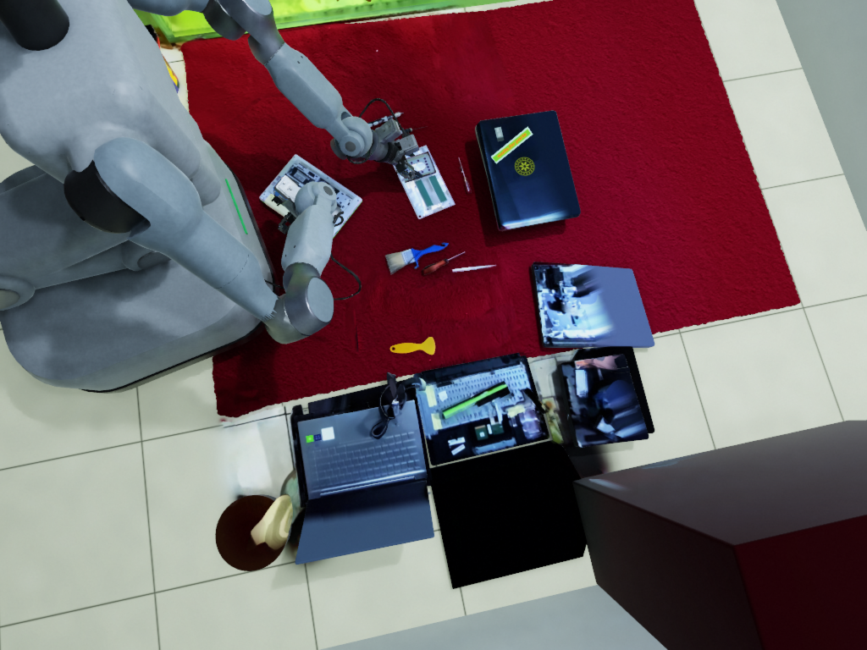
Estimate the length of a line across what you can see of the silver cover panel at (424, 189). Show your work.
Physical size ≈ 12.2 cm
Endpoints: (408, 197), (443, 181)
Apparent size = sqrt((443 - 408)^2 + (197 - 181)^2) = 38 px
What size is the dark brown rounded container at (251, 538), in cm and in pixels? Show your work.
Physical size ≈ 19.0 cm
Endpoints: (215, 534), (290, 531)
Apparent size = sqrt((290 - 215)^2 + (534 - 531)^2) = 75 px
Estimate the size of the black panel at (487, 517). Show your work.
Physical size ≈ 37.7 cm
Endpoints: (440, 528), (575, 497)
Apparent size = sqrt((575 - 440)^2 + (528 - 497)^2) = 139 px
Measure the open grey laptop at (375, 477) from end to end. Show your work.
Physical size ≈ 31.6 cm
Endpoints: (307, 491), (425, 468)
Apparent size = sqrt((425 - 307)^2 + (491 - 468)^2) = 120 px
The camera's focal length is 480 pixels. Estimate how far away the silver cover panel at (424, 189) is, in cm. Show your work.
Distance = focal length * physical size / apparent size = 480 * 12.2 / 38 = 154.1 cm
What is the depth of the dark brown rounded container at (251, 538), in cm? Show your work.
Distance = focal length * physical size / apparent size = 480 * 19.0 / 75 = 121.6 cm
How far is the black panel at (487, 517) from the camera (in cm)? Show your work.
Distance = focal length * physical size / apparent size = 480 * 37.7 / 139 = 130.2 cm
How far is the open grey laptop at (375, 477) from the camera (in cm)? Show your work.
Distance = focal length * physical size / apparent size = 480 * 31.6 / 120 = 126.4 cm
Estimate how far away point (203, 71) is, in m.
1.540
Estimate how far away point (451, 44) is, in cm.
158.2
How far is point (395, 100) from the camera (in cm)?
153.7
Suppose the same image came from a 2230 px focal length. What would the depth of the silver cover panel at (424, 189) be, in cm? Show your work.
Distance = focal length * physical size / apparent size = 2230 * 12.2 / 38 = 715.9 cm
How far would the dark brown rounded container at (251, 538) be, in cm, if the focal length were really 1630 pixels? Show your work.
Distance = focal length * physical size / apparent size = 1630 * 19.0 / 75 = 412.9 cm
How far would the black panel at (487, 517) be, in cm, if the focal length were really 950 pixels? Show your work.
Distance = focal length * physical size / apparent size = 950 * 37.7 / 139 = 257.7 cm
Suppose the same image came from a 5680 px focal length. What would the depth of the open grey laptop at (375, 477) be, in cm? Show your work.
Distance = focal length * physical size / apparent size = 5680 * 31.6 / 120 = 1495.7 cm
